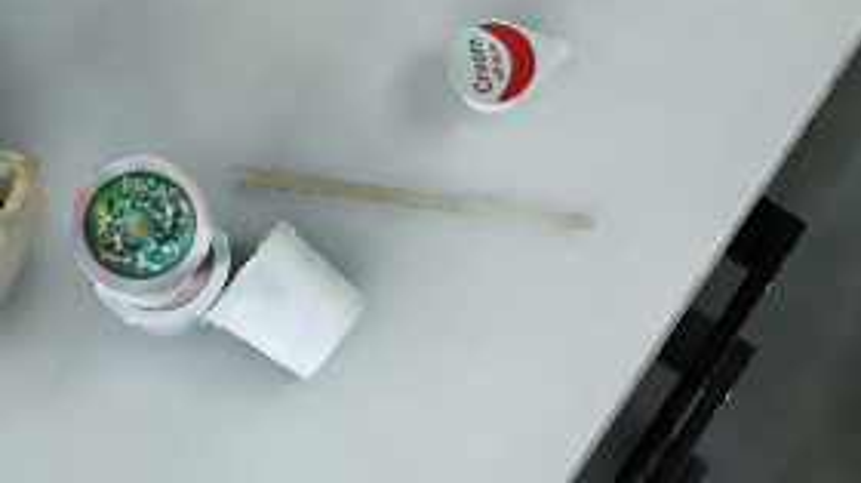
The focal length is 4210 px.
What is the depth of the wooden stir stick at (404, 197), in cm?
159.7
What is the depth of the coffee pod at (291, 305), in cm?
155.3
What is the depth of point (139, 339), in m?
1.573
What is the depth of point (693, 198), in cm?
161.3
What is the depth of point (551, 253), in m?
1.600
